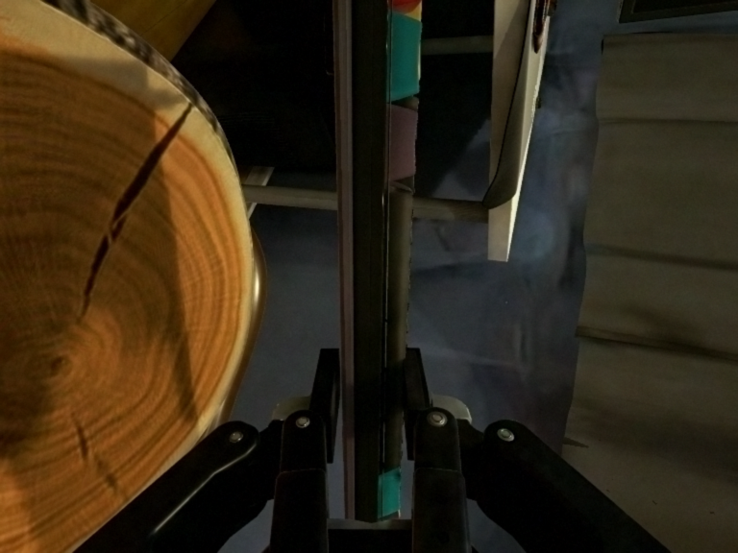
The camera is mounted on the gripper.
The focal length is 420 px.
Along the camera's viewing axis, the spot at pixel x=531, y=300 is 33.3 in out.
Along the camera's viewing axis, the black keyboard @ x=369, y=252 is 5.3 in out.
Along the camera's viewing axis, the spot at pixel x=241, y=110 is 31.2 in out.
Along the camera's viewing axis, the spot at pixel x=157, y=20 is 34.2 in out.
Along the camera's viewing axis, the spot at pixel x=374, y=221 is 5.2 in out.
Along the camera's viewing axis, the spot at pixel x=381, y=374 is 6.2 in out.
